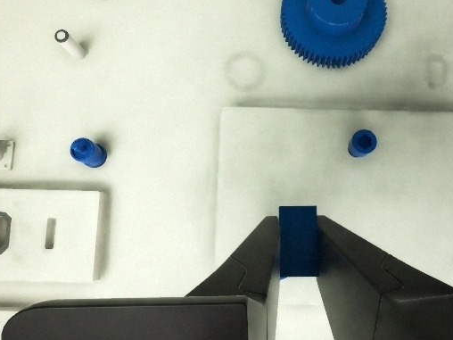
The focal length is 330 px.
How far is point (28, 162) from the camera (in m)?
0.195
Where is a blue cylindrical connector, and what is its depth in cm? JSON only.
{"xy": [83, 149], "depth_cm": 17.9}
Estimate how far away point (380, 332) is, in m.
0.062
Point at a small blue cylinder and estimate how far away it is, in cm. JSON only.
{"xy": [357, 146], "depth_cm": 16.7}
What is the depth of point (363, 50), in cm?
19.2
